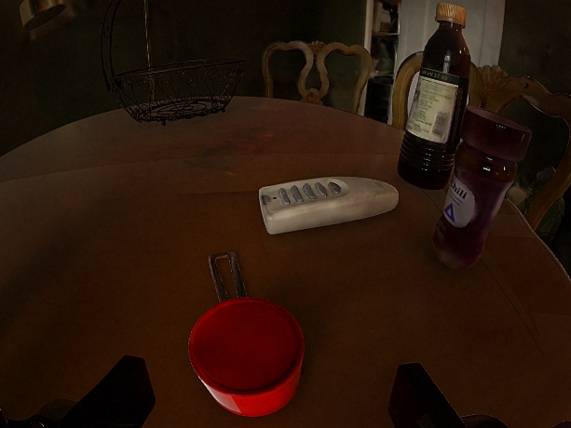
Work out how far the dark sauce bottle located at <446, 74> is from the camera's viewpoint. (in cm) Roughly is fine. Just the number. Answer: 21
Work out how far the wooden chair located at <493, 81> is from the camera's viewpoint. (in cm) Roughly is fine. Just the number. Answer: 38
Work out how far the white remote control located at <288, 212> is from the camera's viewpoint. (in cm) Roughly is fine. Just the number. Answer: 21
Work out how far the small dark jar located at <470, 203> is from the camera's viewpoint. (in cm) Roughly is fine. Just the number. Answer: 15
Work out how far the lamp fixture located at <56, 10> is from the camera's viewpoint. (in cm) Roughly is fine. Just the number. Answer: 62
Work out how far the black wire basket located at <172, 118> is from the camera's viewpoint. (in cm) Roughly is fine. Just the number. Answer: 46
